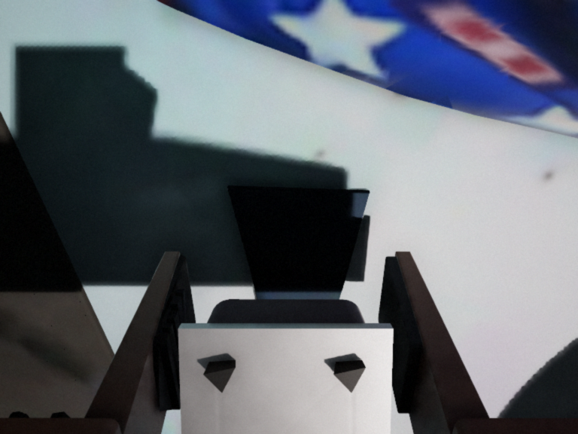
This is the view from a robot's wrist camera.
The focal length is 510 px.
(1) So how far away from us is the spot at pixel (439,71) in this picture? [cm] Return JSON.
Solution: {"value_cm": 12}
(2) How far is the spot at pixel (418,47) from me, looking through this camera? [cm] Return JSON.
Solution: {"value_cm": 11}
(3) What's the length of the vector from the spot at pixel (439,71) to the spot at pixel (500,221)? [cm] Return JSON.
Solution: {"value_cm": 6}
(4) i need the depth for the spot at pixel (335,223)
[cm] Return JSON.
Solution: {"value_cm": 16}
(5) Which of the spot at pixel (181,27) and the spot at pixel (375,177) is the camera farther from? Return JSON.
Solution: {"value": "spot at pixel (375,177)"}
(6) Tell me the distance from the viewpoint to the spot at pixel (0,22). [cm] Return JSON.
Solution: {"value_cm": 13}
